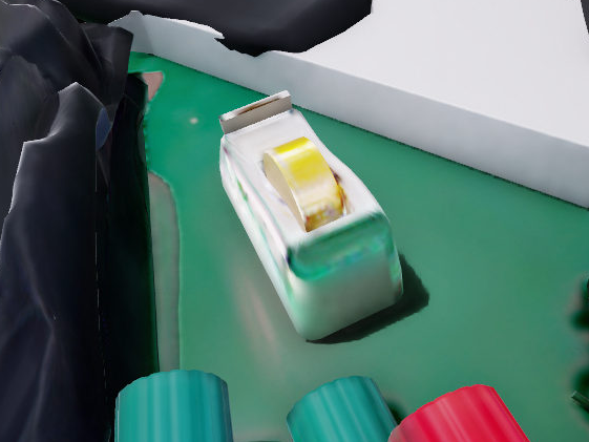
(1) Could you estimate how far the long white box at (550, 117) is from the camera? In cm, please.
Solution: The z-distance from the camera to the long white box at (550, 117) is 26.4 centimeters.
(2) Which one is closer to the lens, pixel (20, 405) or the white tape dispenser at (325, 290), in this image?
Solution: Of pixel (20, 405) and the white tape dispenser at (325, 290), the camera is closer to pixel (20, 405).
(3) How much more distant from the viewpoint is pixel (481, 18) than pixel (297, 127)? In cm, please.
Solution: The range offset of pixel (481, 18) beyond pixel (297, 127) is 4.9 centimeters.
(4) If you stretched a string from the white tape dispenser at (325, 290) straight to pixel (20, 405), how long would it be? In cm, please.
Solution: The Euclidean distance from the white tape dispenser at (325, 290) to pixel (20, 405) measures 11.7 centimeters.
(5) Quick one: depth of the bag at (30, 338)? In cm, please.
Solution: The z-distance from the camera to the bag at (30, 338) is 18.6 centimeters.
